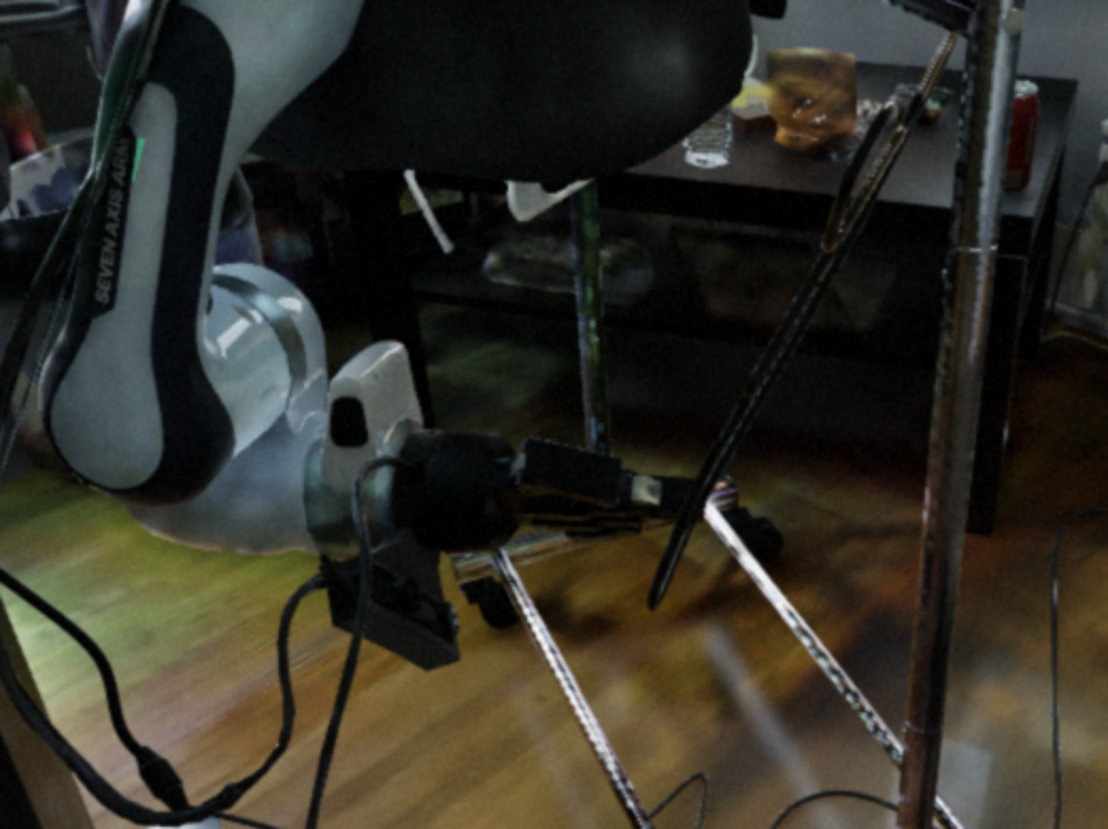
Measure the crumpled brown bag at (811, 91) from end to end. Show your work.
Actual size: about 12.3 cm
Opposite edges: (811, 48), (811, 148)
Size in the image = 148 - 48 = 100 px
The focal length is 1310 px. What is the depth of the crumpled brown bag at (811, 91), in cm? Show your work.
Depth = focal length * actual size / size in the image = 1310 * 12.3 / 100 = 161.1 cm
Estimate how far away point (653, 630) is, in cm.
159.2
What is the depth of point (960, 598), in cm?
165.0
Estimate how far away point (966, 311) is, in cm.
71.9
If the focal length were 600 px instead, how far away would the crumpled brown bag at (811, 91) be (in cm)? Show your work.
Depth = focal length * actual size / size in the image = 600 * 12.3 / 100 = 73.8 cm
